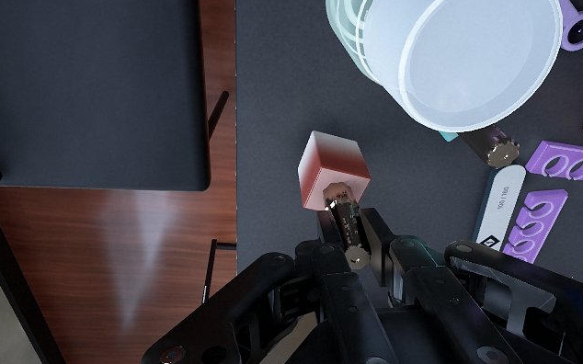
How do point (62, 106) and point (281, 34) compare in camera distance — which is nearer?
point (281, 34)

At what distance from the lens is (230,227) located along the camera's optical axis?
1279 millimetres

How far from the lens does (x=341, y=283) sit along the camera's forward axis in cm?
10.0

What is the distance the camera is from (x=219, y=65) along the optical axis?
3.068 ft

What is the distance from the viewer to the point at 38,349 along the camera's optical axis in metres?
1.523

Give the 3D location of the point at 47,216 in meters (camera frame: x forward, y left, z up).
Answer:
(1.201, 0.840, -0.119)

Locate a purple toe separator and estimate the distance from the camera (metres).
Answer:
[544, 219], 0.286 metres

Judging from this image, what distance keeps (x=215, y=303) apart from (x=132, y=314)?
1.698m

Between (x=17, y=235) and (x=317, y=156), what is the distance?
1460mm

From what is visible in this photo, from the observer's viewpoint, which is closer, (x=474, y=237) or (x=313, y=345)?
(x=313, y=345)

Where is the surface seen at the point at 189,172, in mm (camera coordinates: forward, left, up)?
(594, 173, 16)

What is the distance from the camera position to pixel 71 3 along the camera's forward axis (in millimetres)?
437

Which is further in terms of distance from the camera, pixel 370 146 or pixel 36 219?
pixel 36 219

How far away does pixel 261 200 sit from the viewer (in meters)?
0.268

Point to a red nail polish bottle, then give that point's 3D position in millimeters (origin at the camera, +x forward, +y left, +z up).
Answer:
[333,166], at (185, -22, 8)

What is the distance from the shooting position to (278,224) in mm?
284

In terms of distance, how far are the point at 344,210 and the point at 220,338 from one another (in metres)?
0.098

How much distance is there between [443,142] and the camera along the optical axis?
0.247 m

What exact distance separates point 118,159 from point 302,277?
0.539 m
